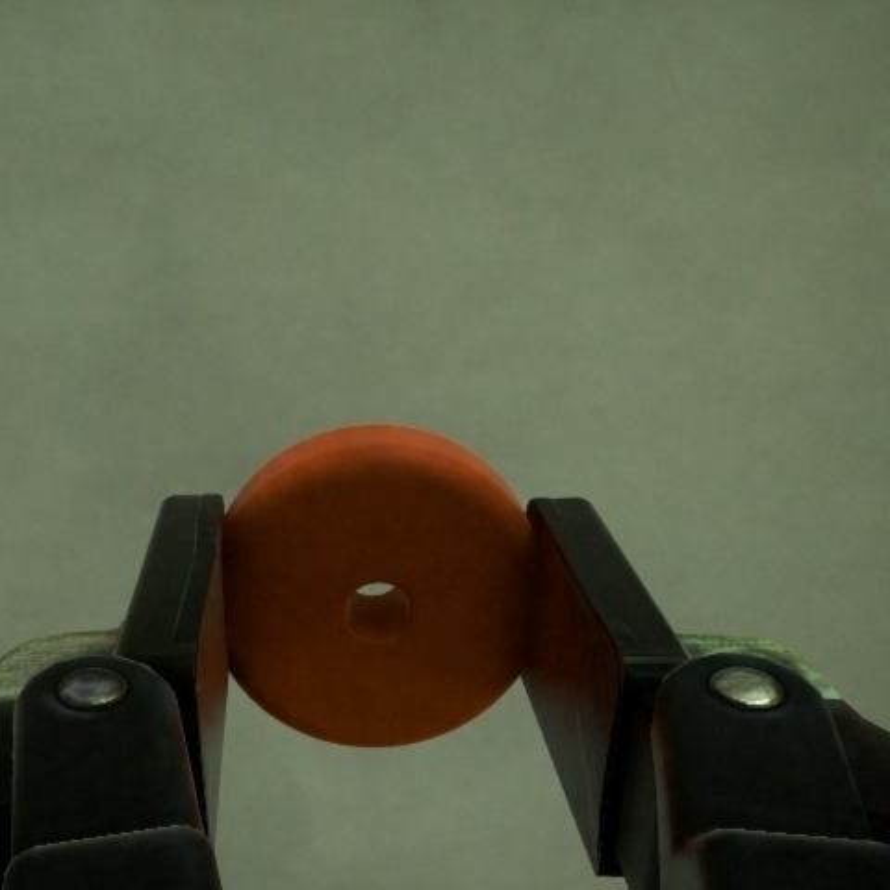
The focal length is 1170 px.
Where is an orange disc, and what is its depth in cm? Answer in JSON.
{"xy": [325, 673], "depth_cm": 12.9}
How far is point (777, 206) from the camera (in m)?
0.253
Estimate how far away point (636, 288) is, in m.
0.259
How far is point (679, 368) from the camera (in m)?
0.266
